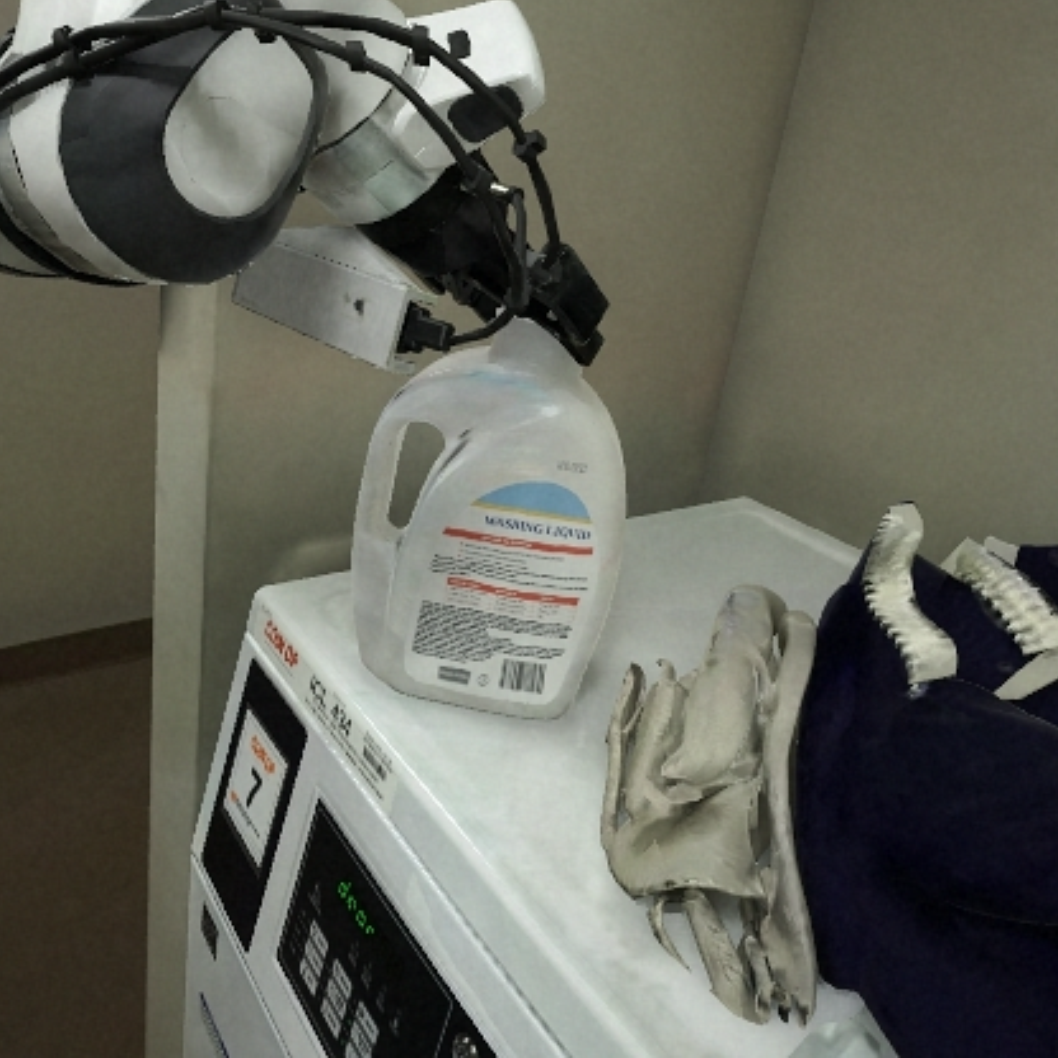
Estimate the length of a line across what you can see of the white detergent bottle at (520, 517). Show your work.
Actual size ≈ 18.0 cm
Edges: (361, 486), (622, 538)
Size in the image = √((622 − 361)² + (538 − 486)²) = 266 px
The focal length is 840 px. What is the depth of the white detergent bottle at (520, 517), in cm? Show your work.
Depth = focal length × actual size / size in the image = 840 × 18.0 / 266 = 56.8 cm
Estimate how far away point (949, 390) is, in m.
0.98
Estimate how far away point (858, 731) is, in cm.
47.0
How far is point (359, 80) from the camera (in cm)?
34.6
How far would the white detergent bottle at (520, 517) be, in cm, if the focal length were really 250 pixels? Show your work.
Depth = focal length × actual size / size in the image = 250 × 18.0 / 266 = 16.9 cm
